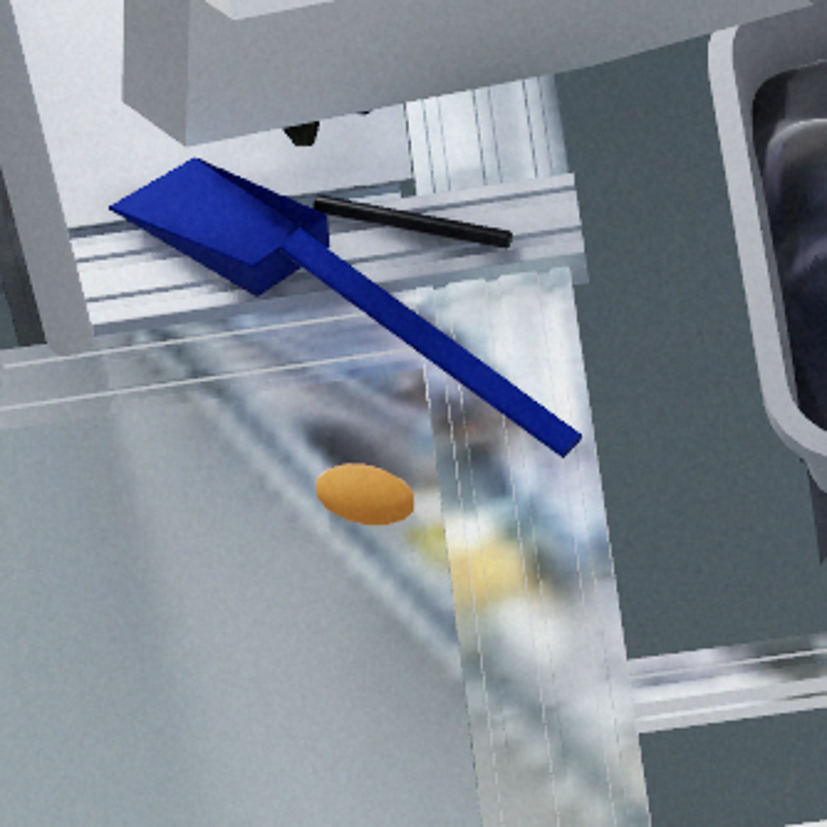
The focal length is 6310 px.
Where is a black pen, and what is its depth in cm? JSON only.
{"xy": [434, 224], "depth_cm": 363.2}
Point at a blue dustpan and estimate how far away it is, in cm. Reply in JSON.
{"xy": [214, 221], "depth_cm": 365.7}
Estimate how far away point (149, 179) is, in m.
3.694
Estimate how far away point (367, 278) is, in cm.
359.2
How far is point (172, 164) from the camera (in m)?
3.698
